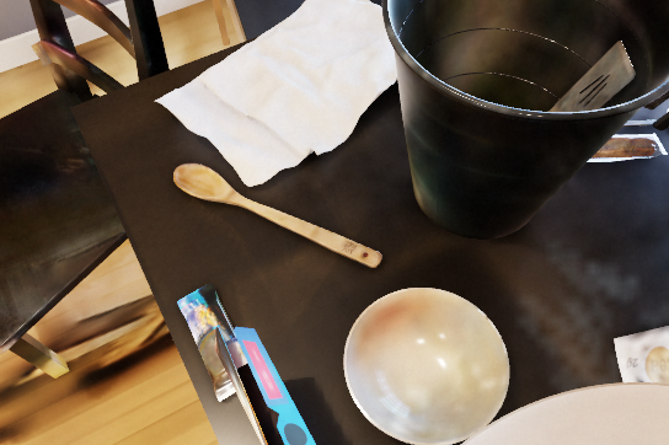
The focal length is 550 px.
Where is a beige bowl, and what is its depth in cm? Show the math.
Position in the image: (413, 368)
Edges: (344, 366), (509, 366)
Apparent span = 509 - 344 = 165 px
Actual span ≈ 16.5 cm
Distance from the camera = focal length · actual span / apparent span = 550 · 16.5 / 165 = 55.0 cm
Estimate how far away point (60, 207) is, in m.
1.09
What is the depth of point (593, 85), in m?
0.59
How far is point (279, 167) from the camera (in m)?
0.72
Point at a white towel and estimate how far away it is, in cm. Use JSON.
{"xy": [255, 102], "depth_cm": 77.7}
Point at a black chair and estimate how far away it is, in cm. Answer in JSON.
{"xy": [20, 207], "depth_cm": 109.6}
